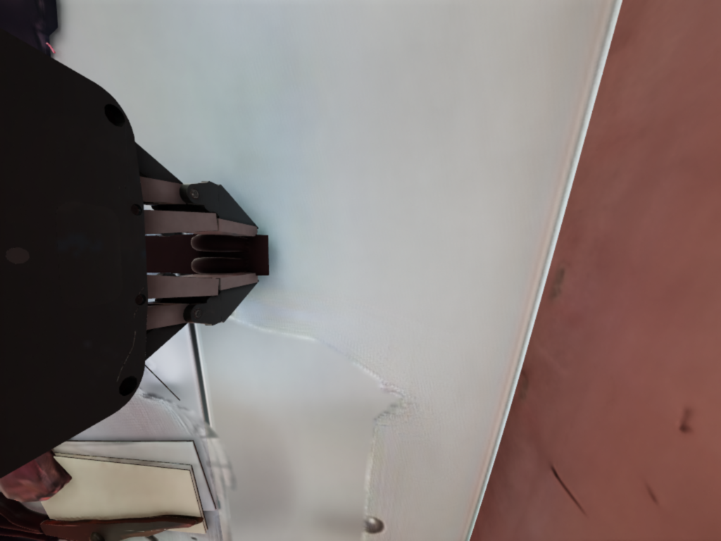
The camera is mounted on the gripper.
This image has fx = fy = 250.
The surface at [629, 27] and the surface at [158, 437]: which is further from the camera?
surface at [629, 27]
At what distance from the camera does the surface at [569, 245] appear, in centimeters? Just the number.
37.6
Do you think the surface at [643, 35] or the surface at [134, 207] is closer to the camera?
surface at [134, 207]
how far is it the surface at [124, 359] to the surface at [643, 35]
In centimeters, please. Just the number.
53.7
